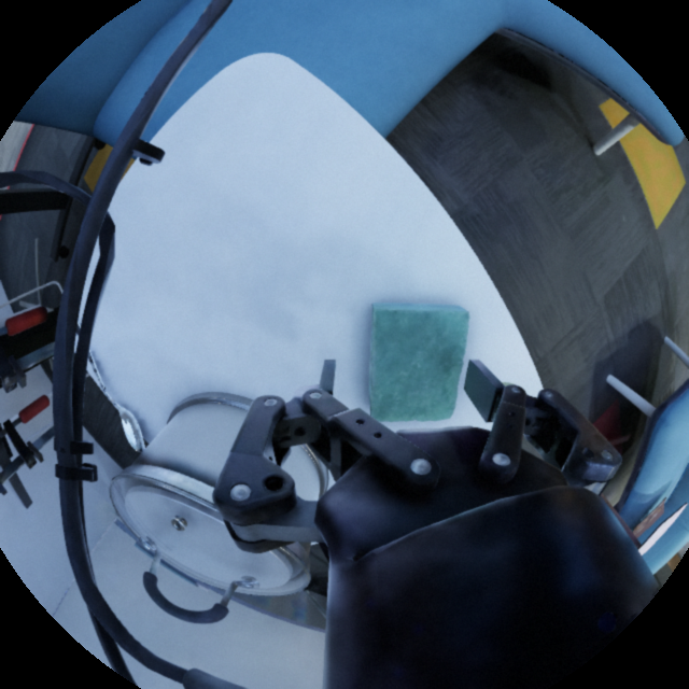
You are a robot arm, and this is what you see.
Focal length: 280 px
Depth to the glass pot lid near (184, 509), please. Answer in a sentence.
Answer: It's roughly 4.6 inches from the lens.
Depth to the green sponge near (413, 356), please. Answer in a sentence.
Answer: It's roughly 6.7 inches from the lens.
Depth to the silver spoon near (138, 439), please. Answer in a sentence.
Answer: It's roughly 9.0 inches from the lens.
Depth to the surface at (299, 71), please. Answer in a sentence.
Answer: It's roughly 4.7 inches from the lens.
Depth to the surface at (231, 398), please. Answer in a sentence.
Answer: It's roughly 8.0 inches from the lens.
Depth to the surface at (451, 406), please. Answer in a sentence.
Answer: It's roughly 7.1 inches from the lens.
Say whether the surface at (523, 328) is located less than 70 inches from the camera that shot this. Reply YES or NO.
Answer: YES
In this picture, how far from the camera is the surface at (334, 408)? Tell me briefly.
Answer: 4.1 inches, roughly.
